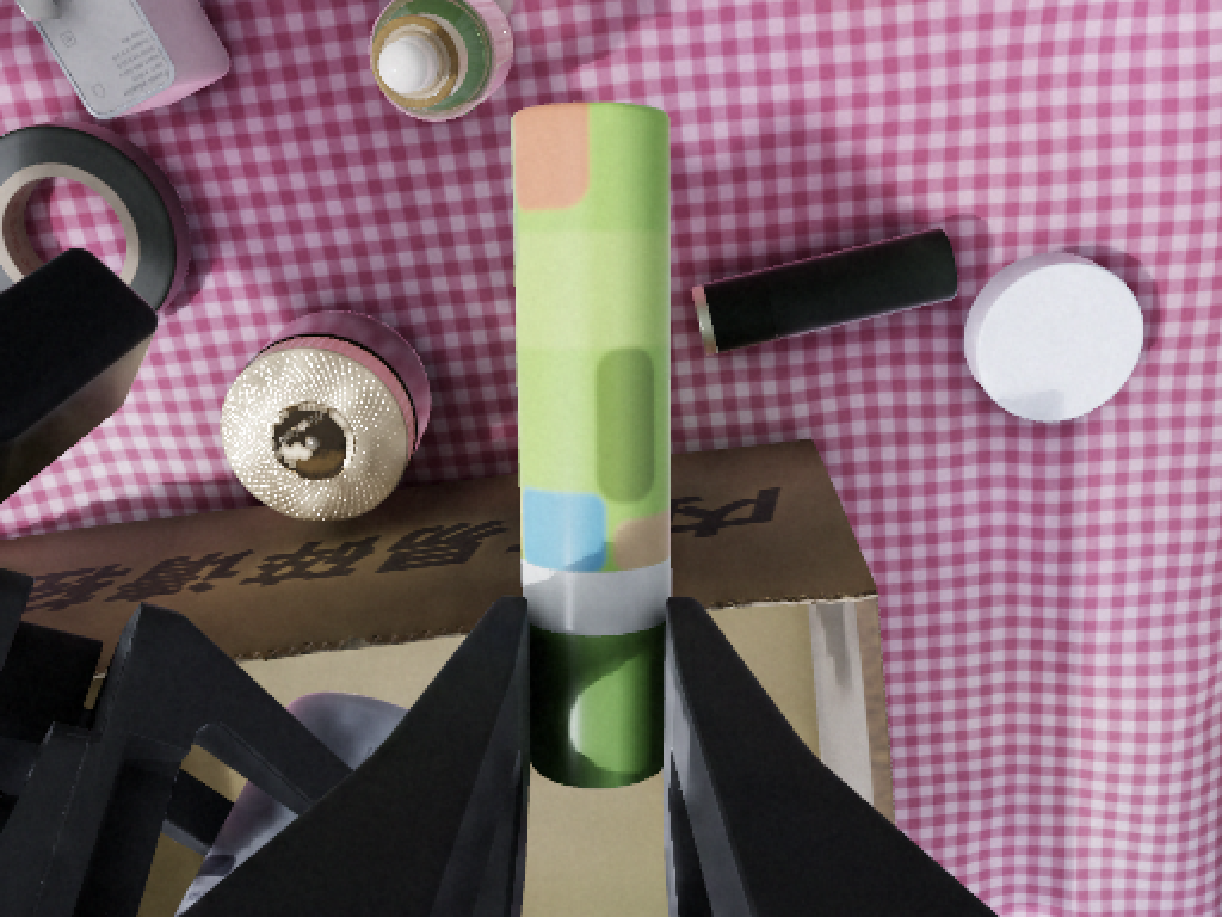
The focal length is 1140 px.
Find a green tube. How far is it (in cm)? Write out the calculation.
Pixel: (595, 681)
Endpoints: (596, 573), (596, 787)
Apparent span = 787 − 573 = 214 px
Actual span ≈ 2.1 cm
Distance from the camera = focal length × actual span ÷ apparent span = 1140 × 2.1 ÷ 214 = 11.2 cm
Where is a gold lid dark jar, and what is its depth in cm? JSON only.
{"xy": [406, 361], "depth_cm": 34.2}
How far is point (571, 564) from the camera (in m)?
0.104
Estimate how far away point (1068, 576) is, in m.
0.383
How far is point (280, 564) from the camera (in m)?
0.326
